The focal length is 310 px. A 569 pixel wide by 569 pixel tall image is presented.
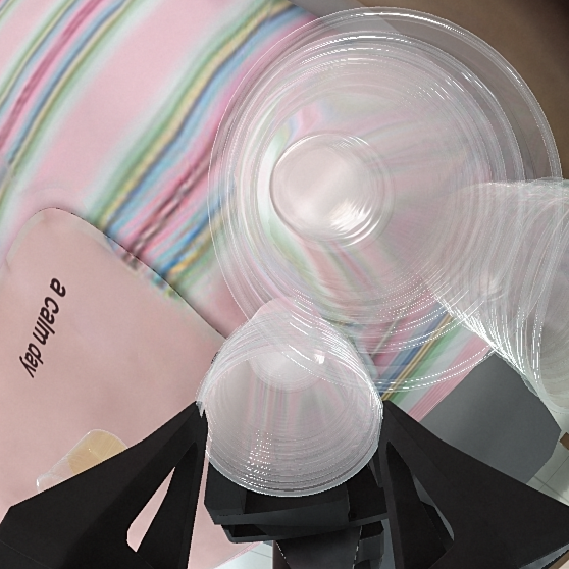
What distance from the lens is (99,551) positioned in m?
0.035

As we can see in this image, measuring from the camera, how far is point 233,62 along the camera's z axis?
0.176 metres

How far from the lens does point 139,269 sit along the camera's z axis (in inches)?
7.56

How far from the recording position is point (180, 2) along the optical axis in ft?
0.514

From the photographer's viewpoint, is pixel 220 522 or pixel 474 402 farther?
pixel 474 402

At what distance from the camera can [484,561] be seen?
0.031 m

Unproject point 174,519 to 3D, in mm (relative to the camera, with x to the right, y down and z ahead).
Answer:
(-34, 72, 73)

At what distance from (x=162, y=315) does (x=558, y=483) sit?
186.3cm

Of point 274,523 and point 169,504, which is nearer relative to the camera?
point 169,504

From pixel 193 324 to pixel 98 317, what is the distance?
0.244ft

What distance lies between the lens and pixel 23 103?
0.157 m

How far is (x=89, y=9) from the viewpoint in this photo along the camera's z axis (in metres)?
0.151

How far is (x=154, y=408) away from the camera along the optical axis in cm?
21.2

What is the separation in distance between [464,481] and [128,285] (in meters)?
0.208

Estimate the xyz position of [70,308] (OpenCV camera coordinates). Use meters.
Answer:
(-0.161, 0.016, 0.199)

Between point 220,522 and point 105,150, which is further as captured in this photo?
point 105,150

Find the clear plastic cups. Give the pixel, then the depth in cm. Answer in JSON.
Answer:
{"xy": [234, 429], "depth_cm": 12.5}

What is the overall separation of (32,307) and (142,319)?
0.354 feet
